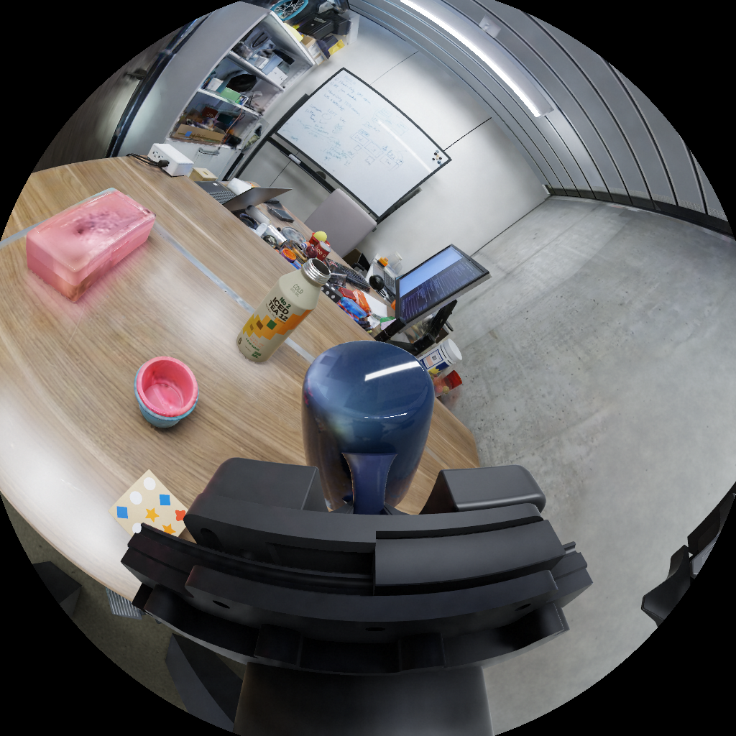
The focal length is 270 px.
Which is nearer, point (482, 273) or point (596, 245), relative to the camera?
point (482, 273)

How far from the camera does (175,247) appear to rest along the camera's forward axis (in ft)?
1.224

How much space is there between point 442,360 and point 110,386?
1.087m

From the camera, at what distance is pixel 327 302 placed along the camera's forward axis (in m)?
0.688

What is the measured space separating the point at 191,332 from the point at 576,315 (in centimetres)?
131.6

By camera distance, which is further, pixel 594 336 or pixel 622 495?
pixel 594 336

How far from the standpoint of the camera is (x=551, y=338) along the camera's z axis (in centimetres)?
96.1

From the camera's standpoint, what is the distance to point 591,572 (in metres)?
0.349

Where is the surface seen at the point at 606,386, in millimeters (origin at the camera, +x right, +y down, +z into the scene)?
(790, 61, 637)

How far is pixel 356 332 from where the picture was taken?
712 millimetres

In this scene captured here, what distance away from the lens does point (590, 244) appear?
103.0 centimetres

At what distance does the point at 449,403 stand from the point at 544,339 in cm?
53.6

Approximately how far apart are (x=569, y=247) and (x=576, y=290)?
442 millimetres

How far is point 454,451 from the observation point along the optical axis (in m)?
0.763

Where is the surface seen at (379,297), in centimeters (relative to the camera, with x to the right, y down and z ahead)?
(6.2, -39.2, 144.9)

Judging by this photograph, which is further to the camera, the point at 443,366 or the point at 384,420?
the point at 443,366

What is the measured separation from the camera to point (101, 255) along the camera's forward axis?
0.659 feet
